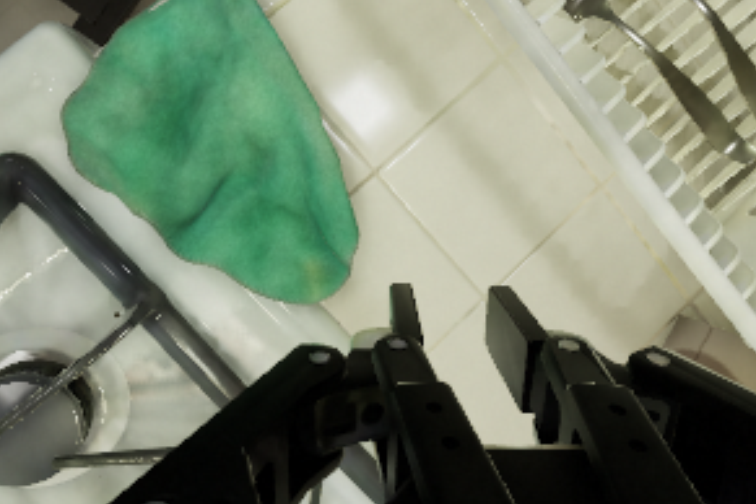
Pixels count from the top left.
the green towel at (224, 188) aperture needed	12 centimetres
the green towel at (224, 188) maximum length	18 centimetres
